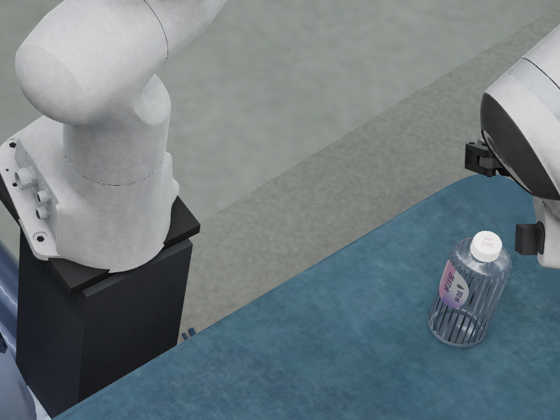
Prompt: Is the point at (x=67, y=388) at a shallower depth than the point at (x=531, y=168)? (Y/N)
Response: N

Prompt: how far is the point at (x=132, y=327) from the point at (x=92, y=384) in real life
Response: 0.1 m

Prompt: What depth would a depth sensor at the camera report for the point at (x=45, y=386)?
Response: 2.4 m

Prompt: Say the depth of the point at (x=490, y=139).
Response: 1.7 m

